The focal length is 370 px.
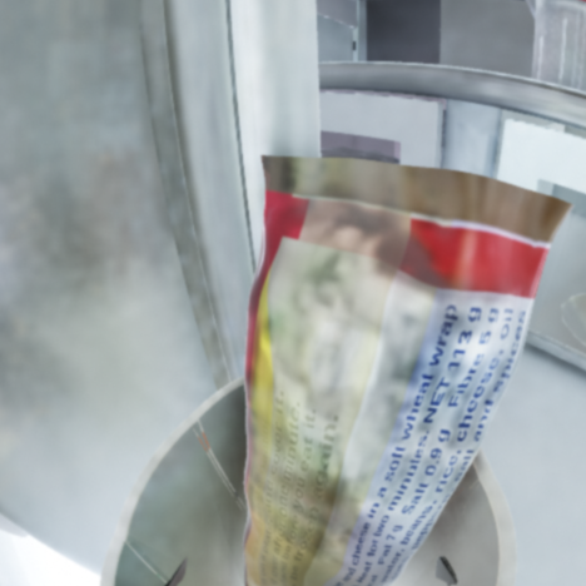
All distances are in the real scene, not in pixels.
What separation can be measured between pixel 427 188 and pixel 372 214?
0.012 metres

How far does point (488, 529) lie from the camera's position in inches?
2.24

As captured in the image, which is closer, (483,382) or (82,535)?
(483,382)

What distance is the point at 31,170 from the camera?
67 mm

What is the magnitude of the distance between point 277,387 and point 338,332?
0.020 meters

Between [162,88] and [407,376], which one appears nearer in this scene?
[407,376]

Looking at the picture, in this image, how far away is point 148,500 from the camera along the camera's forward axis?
2.55 inches

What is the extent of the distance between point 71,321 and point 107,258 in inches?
0.78

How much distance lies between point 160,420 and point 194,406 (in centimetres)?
1.6

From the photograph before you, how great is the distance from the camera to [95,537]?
0.113 meters

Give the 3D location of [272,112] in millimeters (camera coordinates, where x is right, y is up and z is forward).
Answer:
(-5, 43, 79)

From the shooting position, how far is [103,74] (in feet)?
0.230

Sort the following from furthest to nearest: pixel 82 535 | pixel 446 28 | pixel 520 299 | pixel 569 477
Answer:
pixel 446 28 > pixel 569 477 > pixel 82 535 > pixel 520 299

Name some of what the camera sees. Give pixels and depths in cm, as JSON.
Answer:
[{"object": "snack packet", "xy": [393, 286], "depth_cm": 6.7}]

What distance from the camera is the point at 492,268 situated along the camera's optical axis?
0.192ft

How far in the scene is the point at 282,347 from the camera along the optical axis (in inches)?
2.98

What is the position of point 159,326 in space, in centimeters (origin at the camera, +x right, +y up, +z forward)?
(-4.3, -1.0, 11.2)

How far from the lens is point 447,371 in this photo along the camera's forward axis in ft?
0.203
